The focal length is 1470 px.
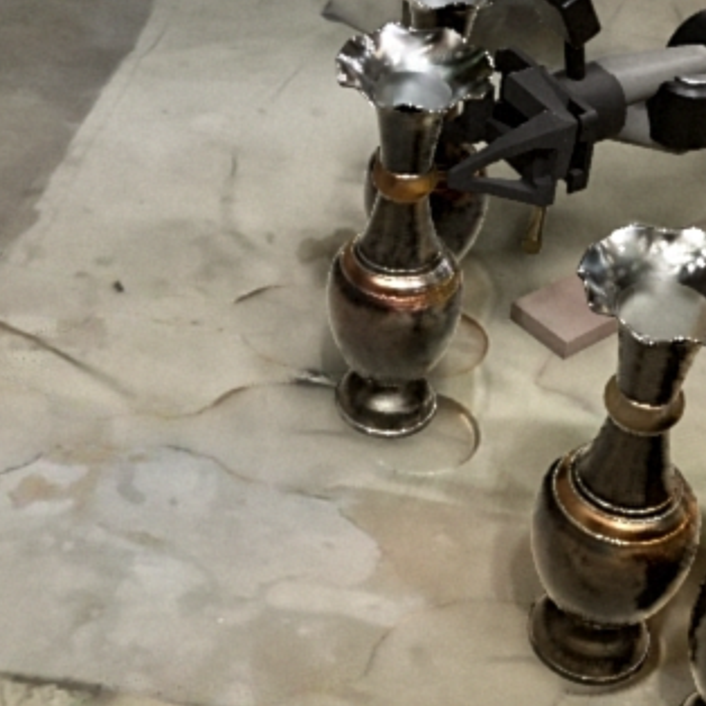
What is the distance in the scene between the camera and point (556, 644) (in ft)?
3.152

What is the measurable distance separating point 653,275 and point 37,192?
2.222 feet

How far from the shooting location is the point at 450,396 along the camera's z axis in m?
1.147

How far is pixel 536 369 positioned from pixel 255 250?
0.265m

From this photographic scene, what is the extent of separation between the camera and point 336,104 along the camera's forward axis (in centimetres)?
143.9

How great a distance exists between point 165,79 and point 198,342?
39.5 cm

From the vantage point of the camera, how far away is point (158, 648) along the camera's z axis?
962 millimetres

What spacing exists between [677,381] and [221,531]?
366 millimetres

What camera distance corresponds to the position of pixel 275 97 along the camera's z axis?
4.733 ft

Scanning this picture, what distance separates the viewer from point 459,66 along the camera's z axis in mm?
952

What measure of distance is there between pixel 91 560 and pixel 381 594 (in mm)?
199

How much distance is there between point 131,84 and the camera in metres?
1.453

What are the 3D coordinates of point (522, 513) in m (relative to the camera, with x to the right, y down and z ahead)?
(0.119, 0.113, 1.065)

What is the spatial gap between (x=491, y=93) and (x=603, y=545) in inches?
13.47

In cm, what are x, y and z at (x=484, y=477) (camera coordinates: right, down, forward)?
(9.4, 9.0, 108.7)

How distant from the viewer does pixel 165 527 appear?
103.5 cm

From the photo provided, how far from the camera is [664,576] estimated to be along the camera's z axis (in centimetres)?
87.8

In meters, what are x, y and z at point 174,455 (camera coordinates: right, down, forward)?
(-0.132, 0.076, 1.086)
